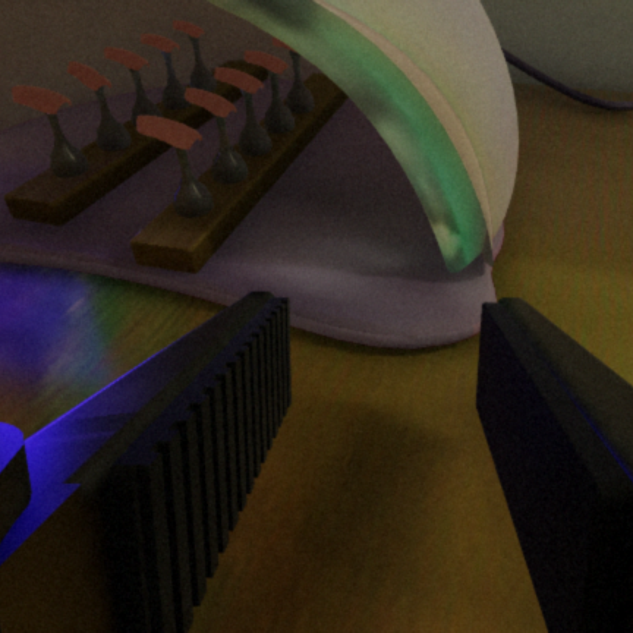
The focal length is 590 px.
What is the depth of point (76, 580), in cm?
4.1
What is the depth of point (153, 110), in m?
0.21
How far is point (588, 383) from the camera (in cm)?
6.3
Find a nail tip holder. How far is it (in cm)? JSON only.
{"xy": [34, 195], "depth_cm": 16.9}
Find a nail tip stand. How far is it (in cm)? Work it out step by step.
Position in the image: (191, 195)
Edge pixels: (161, 117), (206, 213)
Span in the image = √((206 - 161)² + (213 - 117)²) = 106 px
Actual span ≈ 2.6 cm
Distance from the camera = focal length · actual span / span in the image = 590 · 2.6 / 106 = 14.5 cm
